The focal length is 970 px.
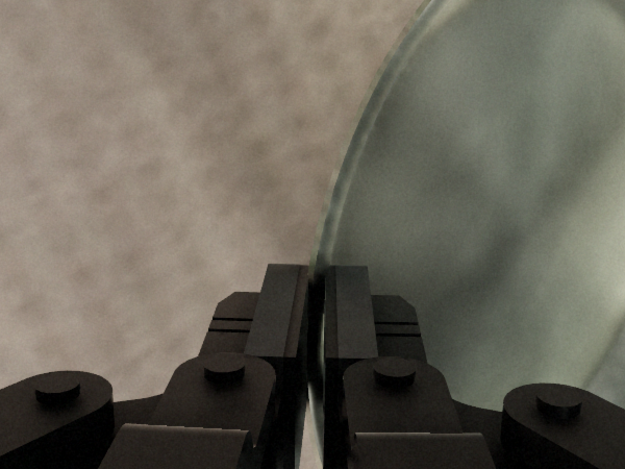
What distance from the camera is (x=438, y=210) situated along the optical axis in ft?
0.61

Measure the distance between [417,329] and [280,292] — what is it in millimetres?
20

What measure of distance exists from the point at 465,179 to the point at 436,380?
81mm

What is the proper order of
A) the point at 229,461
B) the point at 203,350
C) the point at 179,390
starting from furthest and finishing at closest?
1. the point at 203,350
2. the point at 179,390
3. the point at 229,461

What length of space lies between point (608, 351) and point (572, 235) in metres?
0.04

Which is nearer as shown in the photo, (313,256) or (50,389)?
(50,389)

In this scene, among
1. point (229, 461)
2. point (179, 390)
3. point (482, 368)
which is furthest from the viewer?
point (482, 368)

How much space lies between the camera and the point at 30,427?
10.2 cm

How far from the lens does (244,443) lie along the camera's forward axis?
3.59 inches

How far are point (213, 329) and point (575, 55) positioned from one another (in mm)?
106

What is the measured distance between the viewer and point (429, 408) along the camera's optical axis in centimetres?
10.8

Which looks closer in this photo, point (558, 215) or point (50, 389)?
point (50, 389)

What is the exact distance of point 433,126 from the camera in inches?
7.08

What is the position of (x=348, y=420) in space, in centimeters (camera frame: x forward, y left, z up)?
(10.5, -0.4, -2.0)

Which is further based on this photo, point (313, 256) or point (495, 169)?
point (495, 169)

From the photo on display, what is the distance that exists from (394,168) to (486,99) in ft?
0.09

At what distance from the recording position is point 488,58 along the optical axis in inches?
7.26

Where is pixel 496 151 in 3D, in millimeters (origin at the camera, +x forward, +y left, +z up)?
(192, -37, 16)

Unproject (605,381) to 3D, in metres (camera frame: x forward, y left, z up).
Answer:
(0.239, -0.072, -0.036)

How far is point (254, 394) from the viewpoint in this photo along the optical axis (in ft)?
0.36

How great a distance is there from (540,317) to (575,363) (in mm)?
23

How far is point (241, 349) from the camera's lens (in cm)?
13.3

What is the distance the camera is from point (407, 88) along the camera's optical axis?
173mm
